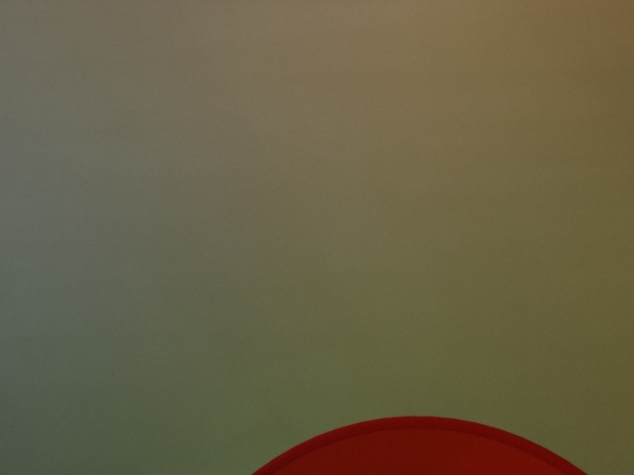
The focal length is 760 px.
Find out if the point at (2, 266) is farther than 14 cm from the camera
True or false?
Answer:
True
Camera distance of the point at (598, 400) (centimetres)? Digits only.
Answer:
18.7
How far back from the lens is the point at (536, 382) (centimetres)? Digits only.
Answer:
18.9
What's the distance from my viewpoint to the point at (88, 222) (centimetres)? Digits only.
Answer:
21.2
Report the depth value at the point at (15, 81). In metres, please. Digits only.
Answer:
0.228
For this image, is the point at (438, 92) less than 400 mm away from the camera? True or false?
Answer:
True
